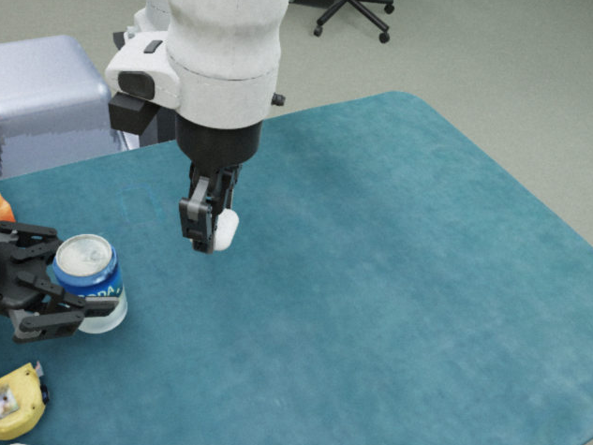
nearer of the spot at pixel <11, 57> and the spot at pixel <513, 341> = The spot at pixel <513, 341>.
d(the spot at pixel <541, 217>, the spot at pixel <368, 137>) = 13.6 in.
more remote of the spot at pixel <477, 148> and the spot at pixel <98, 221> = The spot at pixel <477, 148>.
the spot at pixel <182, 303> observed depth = 27.5 in.
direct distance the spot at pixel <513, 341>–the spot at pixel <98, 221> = 24.3 in.
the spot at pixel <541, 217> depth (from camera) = 36.3 in.
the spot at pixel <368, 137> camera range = 39.3 in.
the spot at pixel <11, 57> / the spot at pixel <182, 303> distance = 22.9 in.
